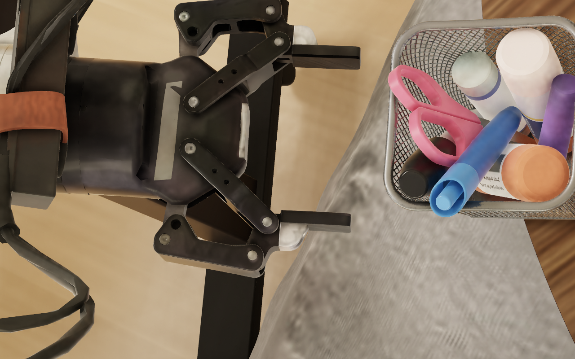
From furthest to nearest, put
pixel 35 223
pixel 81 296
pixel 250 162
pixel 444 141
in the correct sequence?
1. pixel 35 223
2. pixel 250 162
3. pixel 444 141
4. pixel 81 296

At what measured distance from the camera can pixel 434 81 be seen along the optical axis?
735 mm

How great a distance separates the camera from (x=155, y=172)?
29.84 inches

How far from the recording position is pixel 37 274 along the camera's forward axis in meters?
2.027

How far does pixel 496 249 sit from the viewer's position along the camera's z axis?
4.201ft

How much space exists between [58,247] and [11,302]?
0.106 metres

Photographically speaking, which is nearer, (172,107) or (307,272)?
(172,107)

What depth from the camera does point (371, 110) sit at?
1495mm

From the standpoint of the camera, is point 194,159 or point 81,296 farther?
point 194,159

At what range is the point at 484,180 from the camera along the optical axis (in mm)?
756

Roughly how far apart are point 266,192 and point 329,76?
0.767 feet

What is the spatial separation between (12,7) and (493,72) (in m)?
0.666

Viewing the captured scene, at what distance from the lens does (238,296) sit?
1727 mm

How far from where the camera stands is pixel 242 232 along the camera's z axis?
5.626 feet

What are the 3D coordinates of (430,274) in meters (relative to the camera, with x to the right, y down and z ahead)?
(0.132, 0.088, 1.307)

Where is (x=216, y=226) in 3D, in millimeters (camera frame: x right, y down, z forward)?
(-83, 55, 1651)

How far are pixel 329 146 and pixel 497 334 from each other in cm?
66.0
